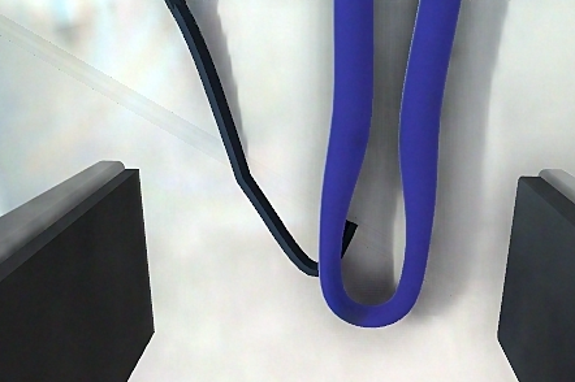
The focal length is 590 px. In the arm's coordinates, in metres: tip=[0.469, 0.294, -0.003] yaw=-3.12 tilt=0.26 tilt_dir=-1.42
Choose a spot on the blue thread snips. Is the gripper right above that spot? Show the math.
Blue thread snips: at (346, 81)
Going straight down, the gripper lands at: (334, 237)
Error right in the image ≈ 0.003 m
Error up in the image ≈ 0.032 m
Image right, in the arm's axes = (cos(yaw), sin(yaw)) = (cos(-3.12), sin(-3.12)) = (-1.000, -0.022)
Image up, in the arm's axes = (-sin(yaw), cos(yaw)) = (0.022, -1.000)
Move = error right × image right + error up × image up = 0.003 × (-1.000, -0.022) + 0.032 × (0.022, -1.000) = (-0.002, -0.032) m
Target = tip + move = (0.469, 0.294) + (-0.002, -0.032) = (0.467, 0.262) m
Length of the move = √((-0.002)² + (-0.032)²) = 0.032 m
Lined up (within 0.02 m)? 0.032 ≥ 0.02, so no
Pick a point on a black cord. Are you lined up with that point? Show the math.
Black cord: at (232, 147)
Going straight down, the gripper lands at: (334, 237)
Error right in the image ≈ -0.023 m
Error up in the image ≈ 0.018 m
Image right, in the arm's axes = (cos(yaw), sin(yaw)) = (cos(-3.12), sin(-3.12)) = (-1.000, -0.022)
Image up, in the arm's axes = (-sin(yaw), cos(yaw)) = (0.022, -1.000)
Move = error right × image right + error up × image up = -0.023 × (-1.000, -0.022) + 0.018 × (0.022, -1.000) = (0.023, -0.017) m
Target = tip + move = (0.469, 0.294) + (0.023, -0.017) = (0.492, 0.277) m
Length of the move = √(0.023² + (-0.017)²) = 0.029 m
Lined up (within 0.02 m)? 0.029 ≥ 0.02, so no
